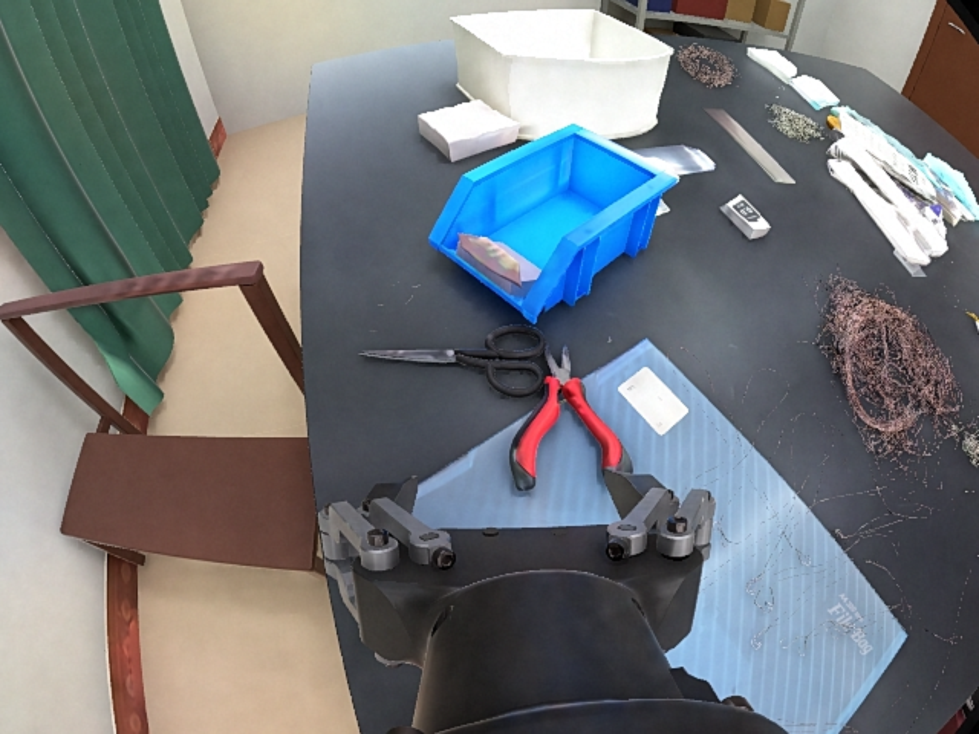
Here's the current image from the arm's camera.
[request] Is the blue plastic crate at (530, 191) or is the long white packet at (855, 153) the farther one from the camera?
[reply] the long white packet
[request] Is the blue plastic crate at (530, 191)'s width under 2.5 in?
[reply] nope
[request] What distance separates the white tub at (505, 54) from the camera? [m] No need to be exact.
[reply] approx. 0.46 m
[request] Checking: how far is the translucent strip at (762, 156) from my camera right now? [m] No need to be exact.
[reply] approx. 0.55 m
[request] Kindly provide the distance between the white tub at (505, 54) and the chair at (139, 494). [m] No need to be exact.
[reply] approx. 0.99 m
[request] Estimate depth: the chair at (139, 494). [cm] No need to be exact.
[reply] approx. 76 cm
